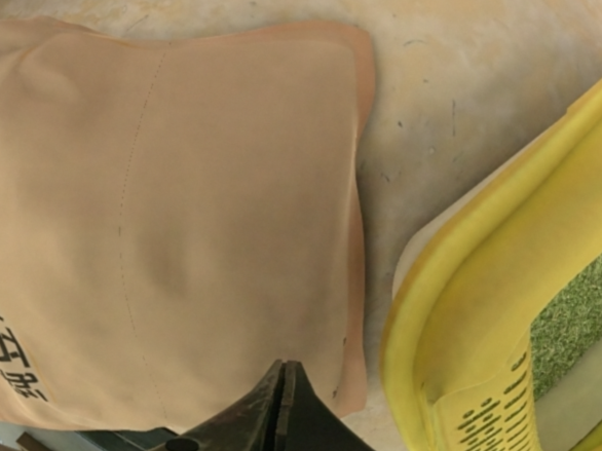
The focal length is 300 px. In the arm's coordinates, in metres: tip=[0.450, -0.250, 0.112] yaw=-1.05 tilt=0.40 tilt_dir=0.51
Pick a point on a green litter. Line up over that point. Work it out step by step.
Green litter: pixel (598, 328)
Spot straight below the gripper: (286, 335)
Error right in the image ~ 0.312 m
Error up in the image ~ -0.074 m, ignoring height (the point only appears above the landing spot because of the viewpoint)
Image right, in the arm's axes = (cos(yaw), sin(yaw)) = (cos(-1.05), sin(-1.05)) = (0.498, -0.867)
Image up, in the arm's axes = (-sin(yaw), cos(yaw)) = (0.867, 0.498)
Move = error right * image right + error up * image up = 0.312 * (0.498, -0.867) + (-0.074) * (0.867, 0.498) = (0.091, -0.307) m
New position = tip + move = (0.450, -0.250) + (0.091, -0.307) = (0.541, -0.557) m
Length of the move = sqrt(0.091**2 + (-0.307)**2) = 0.320 m
Already lined up (within 0.02 m)? 0.320 >= 0.02, so no
